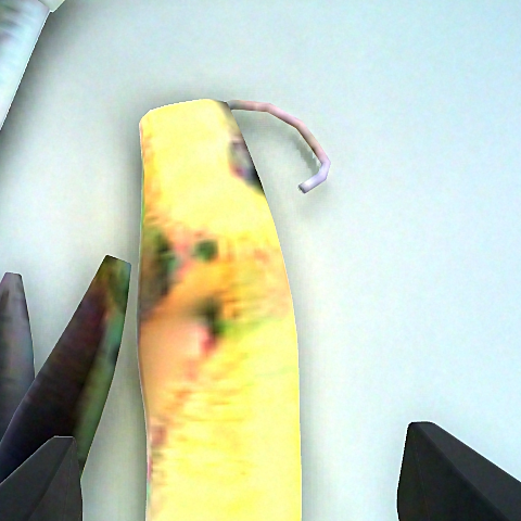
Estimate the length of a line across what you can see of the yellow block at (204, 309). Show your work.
Actual size ≈ 2.4 cm
Opposite edges: (135, 309), (294, 311)
Size in the image = √((294 - 135)² + (311 - 309)²) = 159 px
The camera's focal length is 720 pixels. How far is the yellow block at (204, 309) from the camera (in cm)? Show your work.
Distance from the camera = focal length × actual size / size in the image = 720 × 2.4 / 159 = 10.9 cm
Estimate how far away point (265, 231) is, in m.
0.110
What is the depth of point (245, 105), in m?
0.121
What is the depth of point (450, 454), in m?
0.076
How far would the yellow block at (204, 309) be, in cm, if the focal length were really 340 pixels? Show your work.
Distance from the camera = focal length × actual size / size in the image = 340 × 2.4 / 159 = 5.1 cm
